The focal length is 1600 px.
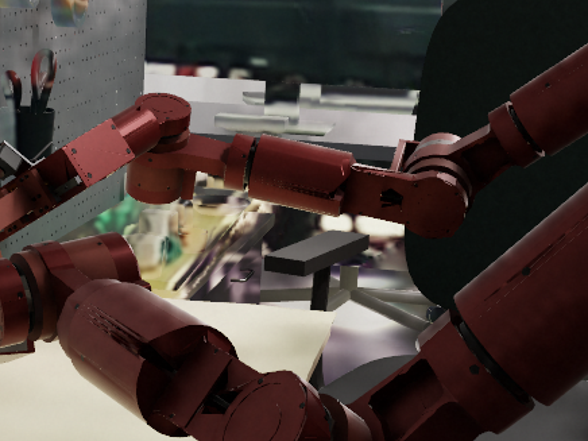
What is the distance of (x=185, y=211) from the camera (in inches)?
115.35

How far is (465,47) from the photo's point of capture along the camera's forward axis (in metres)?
2.75

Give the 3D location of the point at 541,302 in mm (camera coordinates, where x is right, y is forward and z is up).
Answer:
(120, 789, -40)

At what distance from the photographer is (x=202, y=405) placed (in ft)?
2.88

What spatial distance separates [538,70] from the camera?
270.2 centimetres

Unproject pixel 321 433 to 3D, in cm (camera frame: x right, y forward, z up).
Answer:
(1.4, 80.2, -10.6)

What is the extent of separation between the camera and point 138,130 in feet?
5.02

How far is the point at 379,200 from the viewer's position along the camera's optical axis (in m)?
1.59

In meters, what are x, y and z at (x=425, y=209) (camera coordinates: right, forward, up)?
(0.129, 1.584, 0.011)

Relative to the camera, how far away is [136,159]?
159.5 cm

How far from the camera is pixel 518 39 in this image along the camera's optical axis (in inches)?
106.93

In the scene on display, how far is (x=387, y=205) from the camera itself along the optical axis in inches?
62.73
